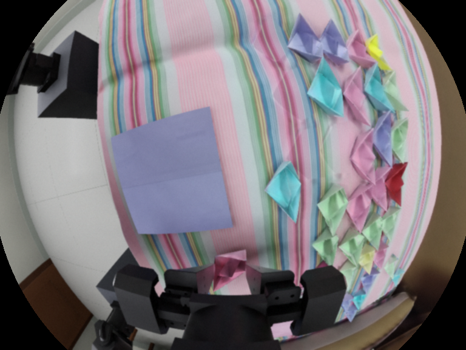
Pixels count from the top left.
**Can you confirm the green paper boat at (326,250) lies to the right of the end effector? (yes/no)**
yes

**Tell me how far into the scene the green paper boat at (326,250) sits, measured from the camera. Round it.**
approximately 8 inches

